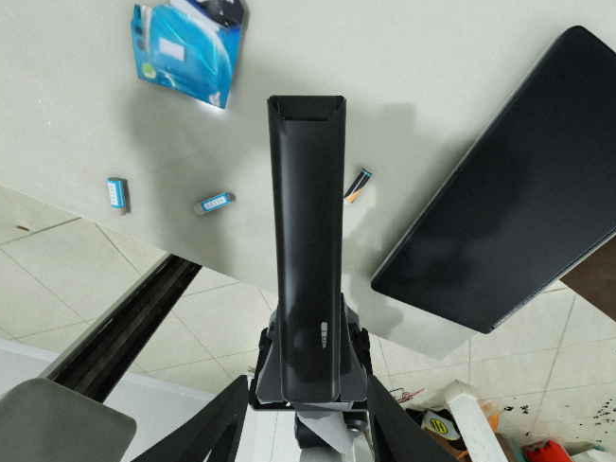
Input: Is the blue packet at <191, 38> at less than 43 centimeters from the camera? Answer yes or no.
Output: yes
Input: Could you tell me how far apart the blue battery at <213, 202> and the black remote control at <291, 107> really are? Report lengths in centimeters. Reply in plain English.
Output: About 24.0 centimeters, straight-line.
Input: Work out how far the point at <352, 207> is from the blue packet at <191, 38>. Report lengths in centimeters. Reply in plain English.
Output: The distance is about 24.0 centimeters.
